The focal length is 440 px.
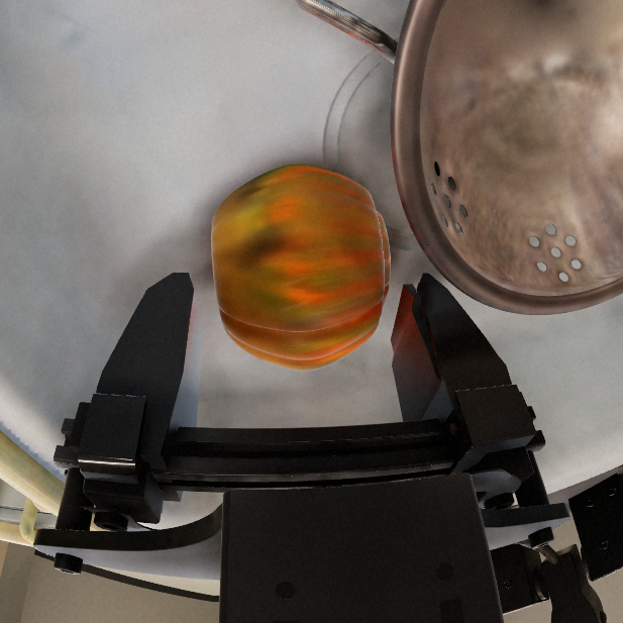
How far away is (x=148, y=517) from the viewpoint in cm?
7.5

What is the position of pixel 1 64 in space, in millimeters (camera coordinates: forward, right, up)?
(66, -65, 52)

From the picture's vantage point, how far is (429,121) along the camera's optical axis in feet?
0.263

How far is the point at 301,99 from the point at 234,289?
0.156 feet

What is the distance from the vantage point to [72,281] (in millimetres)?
99

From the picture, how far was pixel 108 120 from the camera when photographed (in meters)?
0.089

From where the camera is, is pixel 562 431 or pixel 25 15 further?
pixel 562 431

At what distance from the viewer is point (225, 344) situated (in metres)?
0.151

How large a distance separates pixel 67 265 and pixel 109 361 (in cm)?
3.3

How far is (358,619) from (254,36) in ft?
0.333

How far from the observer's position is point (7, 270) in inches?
2.97

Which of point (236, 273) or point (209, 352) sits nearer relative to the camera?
point (236, 273)

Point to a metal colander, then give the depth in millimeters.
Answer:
(507, 60), 83 millimeters

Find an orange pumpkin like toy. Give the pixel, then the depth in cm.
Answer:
(334, 254), 9.8 cm

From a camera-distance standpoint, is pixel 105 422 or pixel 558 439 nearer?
pixel 105 422

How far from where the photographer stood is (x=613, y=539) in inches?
6.30

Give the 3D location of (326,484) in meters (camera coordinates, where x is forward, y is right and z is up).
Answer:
(0.083, 0.004, -0.034)

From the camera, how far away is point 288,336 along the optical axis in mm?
107
